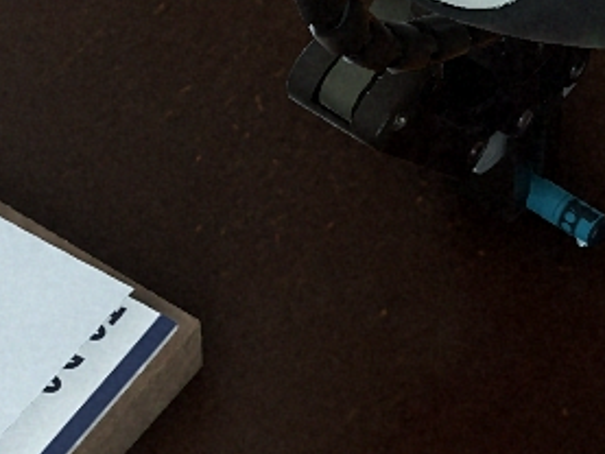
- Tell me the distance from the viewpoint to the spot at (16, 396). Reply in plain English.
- 934mm, roughly.
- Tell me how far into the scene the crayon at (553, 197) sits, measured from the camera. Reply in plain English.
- I'd say 981mm.
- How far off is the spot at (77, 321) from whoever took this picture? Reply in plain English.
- The spot at (77, 321) sits about 946mm away.
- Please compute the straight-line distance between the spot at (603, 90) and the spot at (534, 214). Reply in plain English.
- Just about 43mm.
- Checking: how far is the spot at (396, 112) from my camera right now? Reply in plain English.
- Approximately 889mm.
